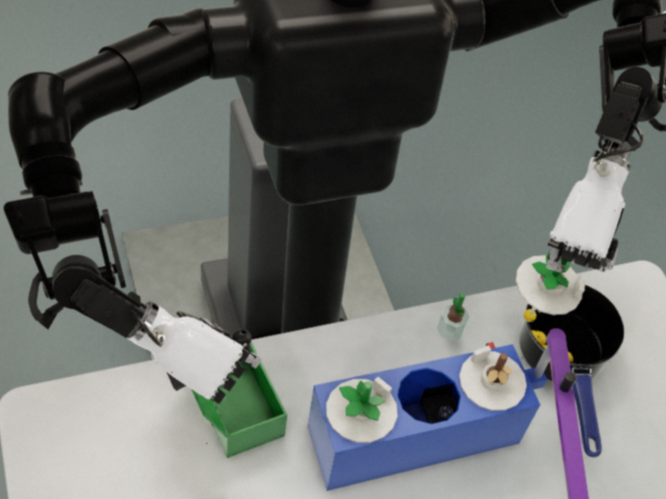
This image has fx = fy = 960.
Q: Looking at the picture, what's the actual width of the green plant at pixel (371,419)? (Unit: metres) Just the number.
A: 0.10
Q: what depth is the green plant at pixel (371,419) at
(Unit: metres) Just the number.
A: 1.40
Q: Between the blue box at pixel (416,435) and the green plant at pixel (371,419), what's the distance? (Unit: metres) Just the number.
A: 0.07
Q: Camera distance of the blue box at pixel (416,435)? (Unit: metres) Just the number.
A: 1.40
